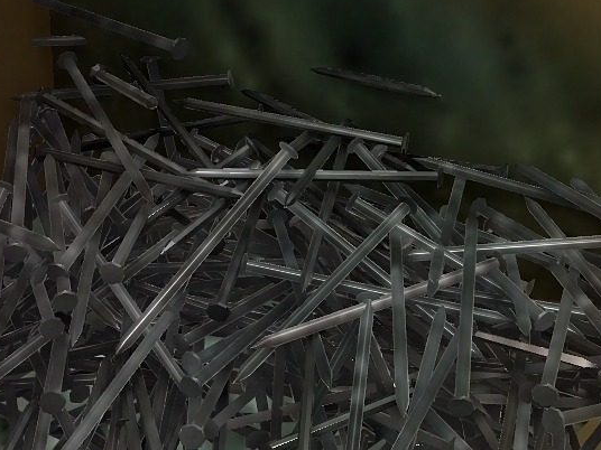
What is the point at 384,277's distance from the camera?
28.6 cm

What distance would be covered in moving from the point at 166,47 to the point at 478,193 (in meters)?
0.10

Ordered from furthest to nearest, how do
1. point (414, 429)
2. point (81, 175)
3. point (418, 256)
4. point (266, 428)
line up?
point (81, 175), point (418, 256), point (266, 428), point (414, 429)

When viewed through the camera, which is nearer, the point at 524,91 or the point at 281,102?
the point at 524,91

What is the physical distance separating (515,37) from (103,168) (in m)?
0.12

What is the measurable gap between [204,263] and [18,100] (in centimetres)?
9.0

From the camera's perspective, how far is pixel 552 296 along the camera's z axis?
34.0cm

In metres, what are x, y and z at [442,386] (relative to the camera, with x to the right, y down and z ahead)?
(0.037, 0.043, 0.279)

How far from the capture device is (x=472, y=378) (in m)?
0.28

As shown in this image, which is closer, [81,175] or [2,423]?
[2,423]

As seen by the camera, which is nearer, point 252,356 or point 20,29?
point 252,356

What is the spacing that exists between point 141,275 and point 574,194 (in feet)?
0.43

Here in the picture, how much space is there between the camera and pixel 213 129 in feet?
1.16

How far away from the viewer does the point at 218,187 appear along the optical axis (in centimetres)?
29.4

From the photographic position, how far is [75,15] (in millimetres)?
330

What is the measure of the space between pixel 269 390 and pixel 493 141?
0.331ft

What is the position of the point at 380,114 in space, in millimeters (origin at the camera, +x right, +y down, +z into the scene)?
(24, -34, 327)

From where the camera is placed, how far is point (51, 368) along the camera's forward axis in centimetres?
27.4

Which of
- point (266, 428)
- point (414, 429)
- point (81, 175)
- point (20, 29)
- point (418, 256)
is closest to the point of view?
point (414, 429)

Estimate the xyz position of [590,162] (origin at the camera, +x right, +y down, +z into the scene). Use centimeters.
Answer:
(8.4, -1.8, 31.1)

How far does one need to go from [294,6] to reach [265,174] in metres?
0.06

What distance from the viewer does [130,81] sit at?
35.5cm

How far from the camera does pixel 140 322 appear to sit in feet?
0.91
